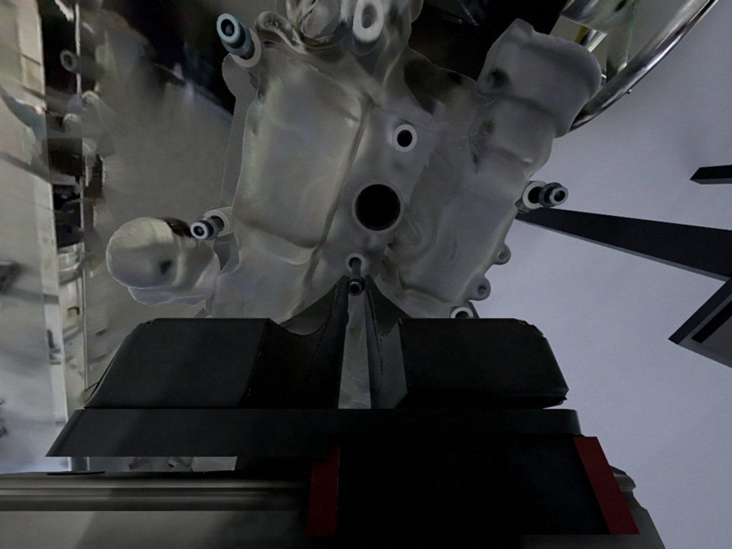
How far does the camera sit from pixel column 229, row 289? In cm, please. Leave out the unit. 15.4
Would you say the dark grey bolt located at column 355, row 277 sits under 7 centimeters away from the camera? no
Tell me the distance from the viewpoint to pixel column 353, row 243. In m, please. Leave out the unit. 0.167
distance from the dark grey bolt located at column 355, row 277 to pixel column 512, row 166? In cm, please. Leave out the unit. 9.6
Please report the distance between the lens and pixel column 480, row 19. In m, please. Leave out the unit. 0.183
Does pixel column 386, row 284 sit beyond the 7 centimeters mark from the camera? yes
